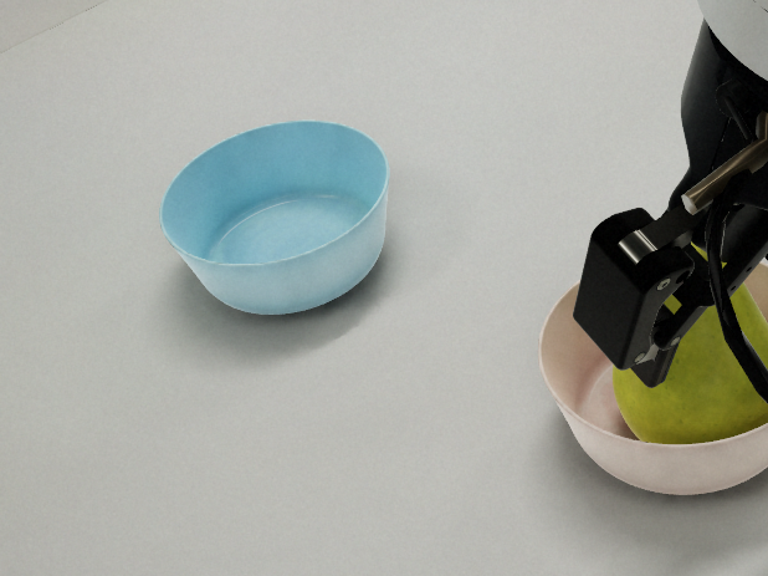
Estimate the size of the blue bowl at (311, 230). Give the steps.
True size ~ 11.7 cm
Opposite edges: (159, 217), (386, 217)
Size in pixels = 386 - 159 = 227 px
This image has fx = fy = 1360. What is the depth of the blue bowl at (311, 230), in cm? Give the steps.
Distance from the camera = focal length * true size / size in pixels = 1360 * 11.7 / 227 = 70.1 cm
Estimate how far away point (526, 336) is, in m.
0.65
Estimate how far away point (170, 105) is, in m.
0.85
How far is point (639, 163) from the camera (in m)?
0.73
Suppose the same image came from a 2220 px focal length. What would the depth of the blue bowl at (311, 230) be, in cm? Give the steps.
Distance from the camera = focal length * true size / size in pixels = 2220 * 11.7 / 227 = 114.4 cm
